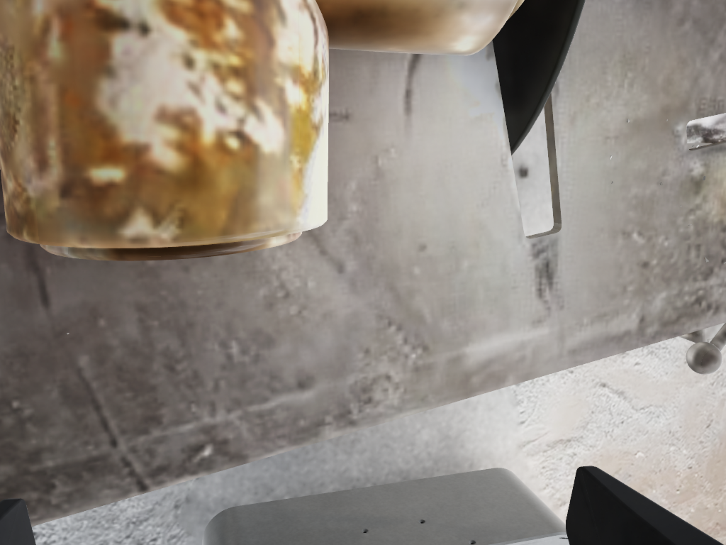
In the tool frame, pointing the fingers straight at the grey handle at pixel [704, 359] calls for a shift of 0.263m to the right and 0.167m down.
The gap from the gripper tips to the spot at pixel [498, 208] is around 0.165m.
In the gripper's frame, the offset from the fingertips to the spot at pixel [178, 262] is 0.045m to the left, 0.010m down and 0.124m forward.
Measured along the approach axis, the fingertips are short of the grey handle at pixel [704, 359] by 0.287m.
